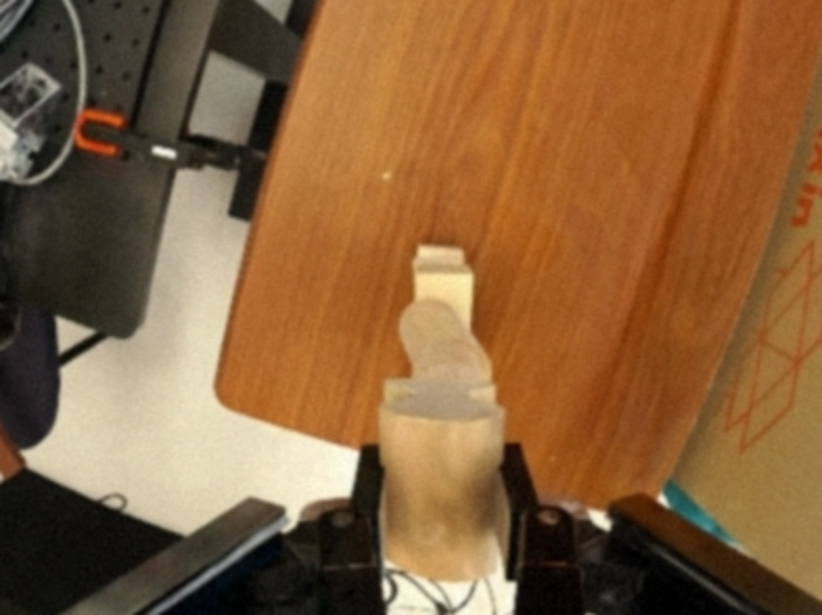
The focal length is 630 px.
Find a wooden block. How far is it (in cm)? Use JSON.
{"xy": [421, 440], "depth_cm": 14.7}
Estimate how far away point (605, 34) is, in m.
0.369
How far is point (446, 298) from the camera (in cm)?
31.5
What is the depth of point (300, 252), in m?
0.399
